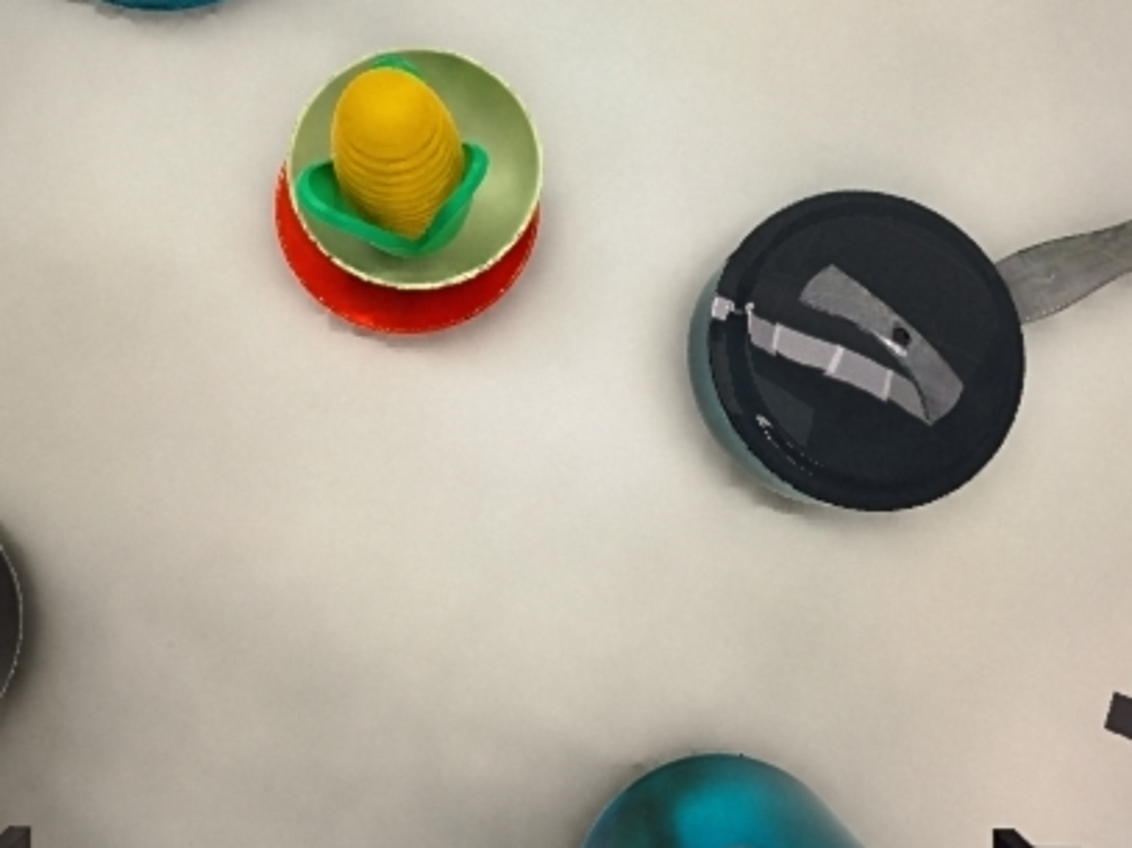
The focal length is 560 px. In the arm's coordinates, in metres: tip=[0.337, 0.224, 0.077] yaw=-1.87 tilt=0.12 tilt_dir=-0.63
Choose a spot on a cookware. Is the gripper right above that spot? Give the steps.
Cookware: at (902, 362)
Spot straight below the gripper: (519, 546)
Offset right in the picture ≈ 0.122 m
Offset up in the picture ≈ 0.065 m
Picture right, in the arm's axes = (cos(yaw), sin(yaw)) = (cos(-1.87), sin(-1.87)) = (-0.295, -0.956)
Picture up, in the arm's axes = (-sin(yaw), cos(yaw)) = (0.956, -0.295)
Move = offset right × picture right + offset up × picture up = 0.122 × (-0.295, -0.956) + 0.065 × (0.956, -0.295) = (0.026, -0.136) m
Target = tip + move = (0.337, 0.224) + (0.026, -0.136) = (0.363, 0.088) m
Length of the move = √(0.026² + (-0.136)²) = 0.138 m
Lined up (within 0.02 m)? 0.138 ≥ 0.02, so no
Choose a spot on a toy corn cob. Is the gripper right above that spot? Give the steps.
Toy corn cob: at (407, 145)
Spot straight below the gripper: (519, 546)
Offset right in the picture ≈ -0.028 m
Offset up in the picture ≈ 0.116 m
Picture right, in the arm's axes = (cos(yaw), sin(yaw)) = (cos(-1.87), sin(-1.87)) = (-0.295, -0.956)
Picture up, in the arm's axes = (-sin(yaw), cos(yaw)) = (0.956, -0.295)
Move = offset right × picture right + offset up × picture up = -0.028 × (-0.295, -0.956) + 0.116 × (0.956, -0.295) = (0.119, -0.007) m
Target = tip + move = (0.337, 0.224) + (0.119, -0.007) = (0.456, 0.217) m
Length of the move = √(0.119² + (-0.007)²) = 0.119 m
Lined up (within 0.02 m)? 0.119 ≥ 0.02, so no
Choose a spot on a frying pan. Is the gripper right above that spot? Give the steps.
Frying pan: at (1086, 268)
Spot straight below the gripper: (519, 546)
Offset right in the picture ≈ 0.208 m
Offset up in the picture ≈ 0.102 m
Picture right, in the arm's axes = (cos(yaw), sin(yaw)) = (cos(-1.87), sin(-1.87)) = (-0.295, -0.956)
Picture up, in the arm's axes = (-sin(yaw), cos(yaw)) = (0.956, -0.295)
Move = offset right × picture right + offset up × picture up = 0.208 × (-0.295, -0.956) + 0.102 × (0.956, -0.295) = (0.036, -0.229) m
Target = tip + move = (0.337, 0.224) + (0.036, -0.229) = (0.373, -0.005) m
Length of the move = √(0.036² + (-0.229)²) = 0.232 m
Lined up (within 0.02 m)? 0.232 ≥ 0.02, so no
